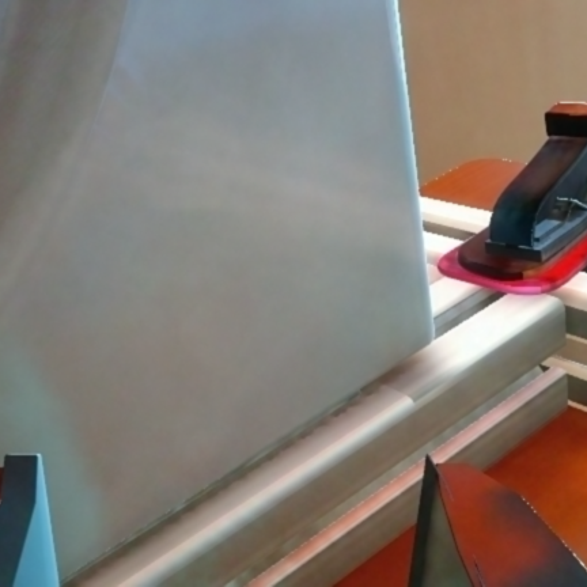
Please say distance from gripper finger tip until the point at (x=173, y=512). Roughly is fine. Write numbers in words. three inches
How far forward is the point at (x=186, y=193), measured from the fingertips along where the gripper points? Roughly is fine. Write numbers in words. three inches
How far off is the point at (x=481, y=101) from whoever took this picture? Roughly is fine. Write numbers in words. twenty-one inches
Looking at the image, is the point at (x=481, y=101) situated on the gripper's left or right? right
